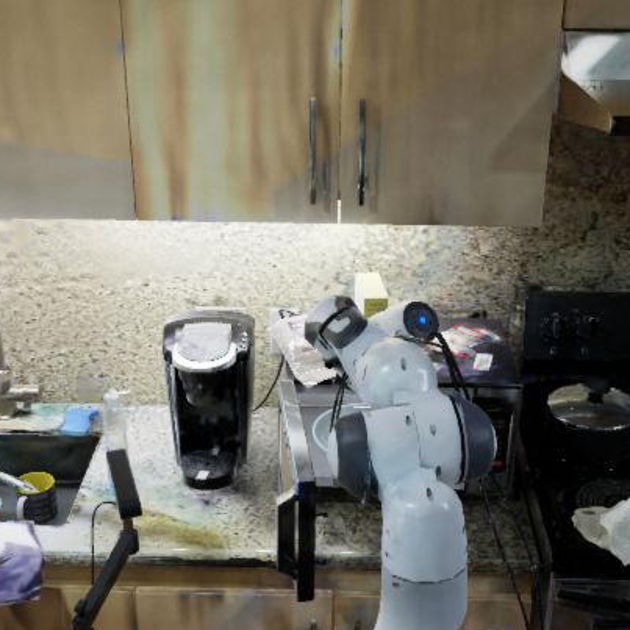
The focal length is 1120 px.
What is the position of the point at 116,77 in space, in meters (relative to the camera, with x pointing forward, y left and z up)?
(2.112, 0.369, 0.441)

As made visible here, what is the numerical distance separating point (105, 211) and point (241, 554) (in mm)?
726

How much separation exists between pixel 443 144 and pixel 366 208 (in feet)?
0.631

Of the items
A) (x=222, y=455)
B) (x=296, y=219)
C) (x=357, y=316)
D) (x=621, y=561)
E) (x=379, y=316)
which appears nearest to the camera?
(x=357, y=316)

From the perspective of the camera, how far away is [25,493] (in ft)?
8.111

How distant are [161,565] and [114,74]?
3.102ft

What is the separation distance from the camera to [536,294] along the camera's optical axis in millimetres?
2503

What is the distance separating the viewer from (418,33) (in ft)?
6.749

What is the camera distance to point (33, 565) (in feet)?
7.181

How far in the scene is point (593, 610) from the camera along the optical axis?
2.116m

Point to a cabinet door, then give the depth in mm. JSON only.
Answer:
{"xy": [210, 103], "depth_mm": 2126}

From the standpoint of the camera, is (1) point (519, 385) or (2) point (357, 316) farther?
(1) point (519, 385)

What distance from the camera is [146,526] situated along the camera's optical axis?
7.447 ft

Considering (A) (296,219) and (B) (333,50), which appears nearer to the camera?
(B) (333,50)

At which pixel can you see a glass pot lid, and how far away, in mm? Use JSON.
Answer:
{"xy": [572, 408], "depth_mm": 2374}

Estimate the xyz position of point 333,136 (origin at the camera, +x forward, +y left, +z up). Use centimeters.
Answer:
(214.2, -3.6, 33.7)

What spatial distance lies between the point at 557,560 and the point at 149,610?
834mm

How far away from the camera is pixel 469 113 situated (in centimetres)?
211.3

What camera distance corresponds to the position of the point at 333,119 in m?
2.128
